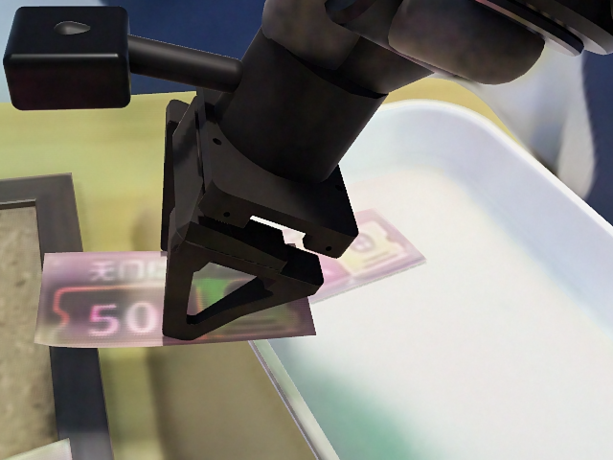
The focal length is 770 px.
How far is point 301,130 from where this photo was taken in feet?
0.959

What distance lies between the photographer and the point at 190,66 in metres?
0.291

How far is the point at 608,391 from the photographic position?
18.22 inches

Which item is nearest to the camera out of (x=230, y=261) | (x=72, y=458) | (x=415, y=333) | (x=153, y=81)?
(x=230, y=261)

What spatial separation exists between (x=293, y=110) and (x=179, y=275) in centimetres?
8.2

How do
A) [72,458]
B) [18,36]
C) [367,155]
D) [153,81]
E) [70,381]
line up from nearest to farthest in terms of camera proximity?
1. [18,36]
2. [72,458]
3. [70,381]
4. [367,155]
5. [153,81]

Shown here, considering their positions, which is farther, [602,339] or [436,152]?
[436,152]

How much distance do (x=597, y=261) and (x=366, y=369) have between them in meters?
0.173

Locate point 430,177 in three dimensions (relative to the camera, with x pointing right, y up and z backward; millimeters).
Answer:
(98, 41, -607)

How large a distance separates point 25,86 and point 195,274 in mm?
147

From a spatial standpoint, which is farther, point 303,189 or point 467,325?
point 467,325

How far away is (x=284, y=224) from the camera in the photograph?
0.957ft

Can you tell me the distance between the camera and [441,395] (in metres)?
0.447

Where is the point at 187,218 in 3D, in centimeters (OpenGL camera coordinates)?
(-4.5, 0.5, -29.0)

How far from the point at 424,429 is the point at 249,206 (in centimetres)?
20.7

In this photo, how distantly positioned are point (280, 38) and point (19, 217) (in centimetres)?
30.1

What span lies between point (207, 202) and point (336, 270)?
0.789 ft

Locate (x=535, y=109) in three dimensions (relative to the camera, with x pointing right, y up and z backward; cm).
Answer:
(19.3, 10.1, -64.5)

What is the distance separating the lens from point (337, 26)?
26.7 cm

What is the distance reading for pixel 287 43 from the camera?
0.917 feet

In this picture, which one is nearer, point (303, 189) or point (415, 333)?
point (303, 189)

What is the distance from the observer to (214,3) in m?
0.653

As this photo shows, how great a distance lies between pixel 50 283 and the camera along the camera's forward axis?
1.230 feet
